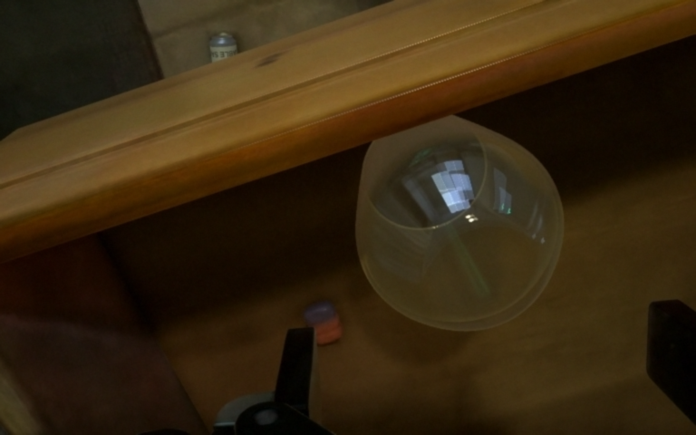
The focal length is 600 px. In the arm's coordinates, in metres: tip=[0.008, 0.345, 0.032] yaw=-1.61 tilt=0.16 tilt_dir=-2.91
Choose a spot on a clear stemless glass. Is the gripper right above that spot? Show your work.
Clear stemless glass: pixel (426, 241)
Going straight down, the gripper lands at: (433, 237)
Gap right in the image ≈ -0.003 m
Gap up in the image ≈ -0.002 m
Image right, in the arm's axes = (cos(yaw), sin(yaw)) = (cos(-1.61), sin(-1.61)) = (-0.039, -0.999)
Image up, in the arm's axes = (-sin(yaw), cos(yaw)) = (0.999, -0.039)
Move = gap right × image right + gap up × image up = -0.003 × (-0.039, -0.999) + (-0.002) × (0.999, -0.039) = (-0.002, 0.003) m
Target = tip + move = (0.008, 0.345) + (-0.002, 0.003) = (0.006, 0.348) m
Distance to move = √((-0.002)² + 0.003²) = 0.004 m
Lined up (within 0.02 m)? 0.004 < 0.02, so yes
